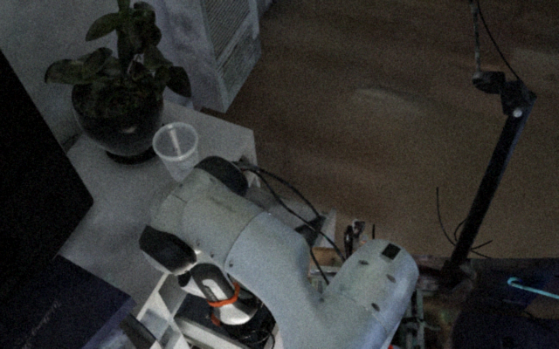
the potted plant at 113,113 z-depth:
1.4 metres.
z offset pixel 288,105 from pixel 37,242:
1.2 metres.
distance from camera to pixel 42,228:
1.3 metres.
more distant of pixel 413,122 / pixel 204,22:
Pixel 413,122.
